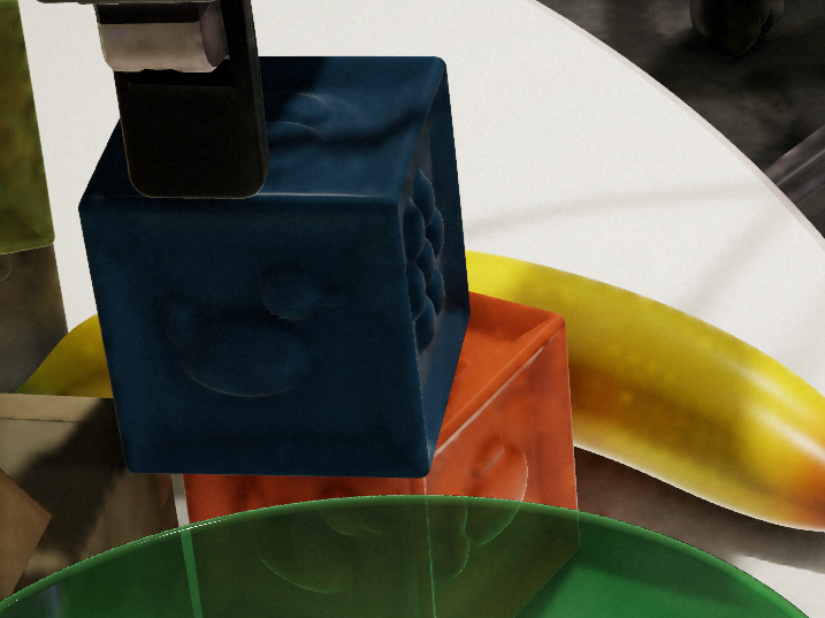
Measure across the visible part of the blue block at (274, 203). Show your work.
Physical span ≈ 7.5 cm
Opposite edges: (274, 56), (274, 475)
Span in the image = 475 - 56 = 419 px
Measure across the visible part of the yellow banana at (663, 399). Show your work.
Physical span ≈ 3.2 cm
Opposite edges: (635, 469), (698, 317)
Span in the image = √((698 - 635)² + (469 - 317)²) = 165 px
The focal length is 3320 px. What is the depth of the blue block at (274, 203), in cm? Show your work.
Distance = focal length · physical span / span in the image = 3320 · 7.5 / 419 = 59.4 cm
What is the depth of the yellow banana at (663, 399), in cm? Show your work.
Distance = focal length · physical span / span in the image = 3320 · 3.2 / 165 = 64.4 cm
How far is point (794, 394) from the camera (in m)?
0.636
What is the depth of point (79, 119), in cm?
80.6
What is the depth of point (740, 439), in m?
0.631
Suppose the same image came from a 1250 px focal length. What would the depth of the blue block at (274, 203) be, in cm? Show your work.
Distance = focal length · physical span / span in the image = 1250 · 7.5 / 419 = 22.4 cm
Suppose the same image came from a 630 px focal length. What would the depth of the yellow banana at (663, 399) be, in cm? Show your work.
Distance = focal length · physical span / span in the image = 630 · 3.2 / 165 = 12.2 cm
